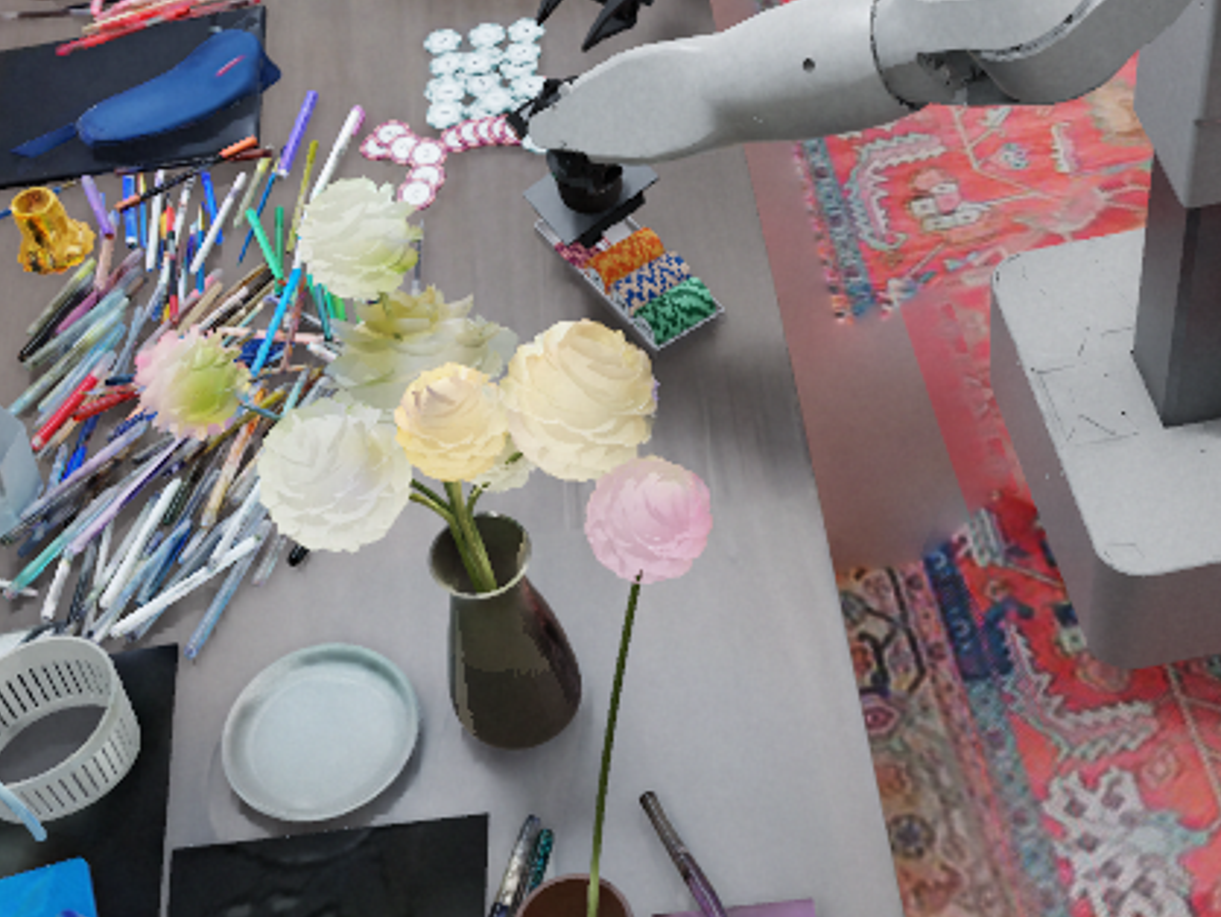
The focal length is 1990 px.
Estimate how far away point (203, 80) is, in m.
2.110
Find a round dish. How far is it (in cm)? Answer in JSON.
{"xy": [325, 749], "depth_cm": 156.0}
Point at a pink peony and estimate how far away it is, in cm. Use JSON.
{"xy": [629, 515], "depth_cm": 128.2}
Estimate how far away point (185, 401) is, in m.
1.439
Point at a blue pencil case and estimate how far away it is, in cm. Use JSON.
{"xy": [235, 71], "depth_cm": 210.9}
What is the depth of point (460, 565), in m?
1.473
